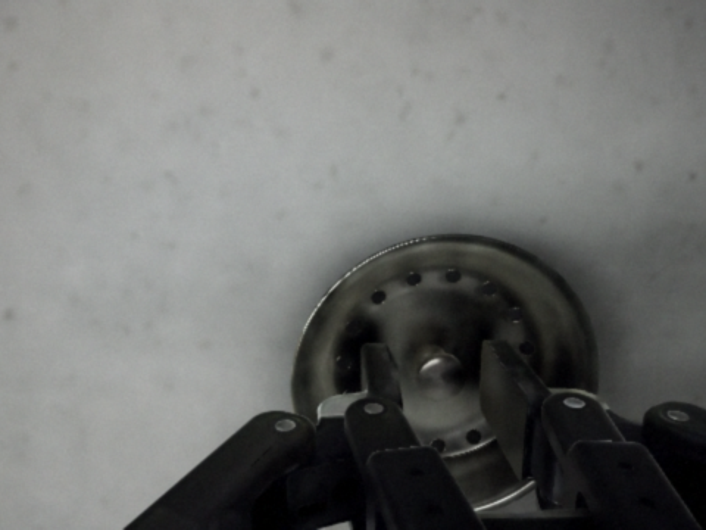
Relative to the camera, the surface at [615, 171] sits at a depth of 17.3 centimeters.
The distance separating the surface at [569, 71] and the surface at [274, 320] is roughly 10.8 centimeters.
The surface at [203, 202] lies at roughly 16.8 centimeters from the camera.
The distance from the camera to the surface at [274, 320] is 17.8 centimeters.
Between the surface at [386, 364] and the surface at [553, 164], the distance is 7.4 centimeters.
